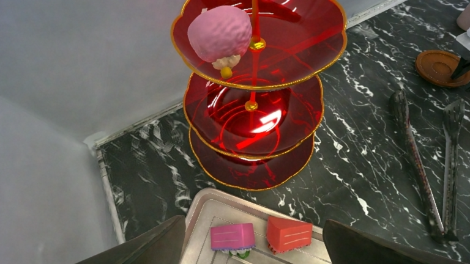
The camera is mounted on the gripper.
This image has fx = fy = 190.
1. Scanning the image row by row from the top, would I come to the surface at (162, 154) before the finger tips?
yes
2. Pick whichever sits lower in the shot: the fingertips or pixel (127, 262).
pixel (127, 262)
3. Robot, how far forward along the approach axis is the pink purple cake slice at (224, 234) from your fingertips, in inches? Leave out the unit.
4.3
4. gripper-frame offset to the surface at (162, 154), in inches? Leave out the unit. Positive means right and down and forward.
(-6.4, 5.5, 9.7)
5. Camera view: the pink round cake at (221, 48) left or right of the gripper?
left
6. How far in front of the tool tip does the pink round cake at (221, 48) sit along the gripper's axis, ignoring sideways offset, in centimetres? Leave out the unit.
10.0
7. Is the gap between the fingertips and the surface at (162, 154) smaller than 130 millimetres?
no
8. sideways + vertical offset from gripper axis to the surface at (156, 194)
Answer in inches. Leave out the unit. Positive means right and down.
(-6.3, 7.3)
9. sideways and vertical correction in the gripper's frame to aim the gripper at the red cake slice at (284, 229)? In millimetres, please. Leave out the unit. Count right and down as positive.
(57, 164)
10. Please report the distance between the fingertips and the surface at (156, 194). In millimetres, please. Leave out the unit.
305
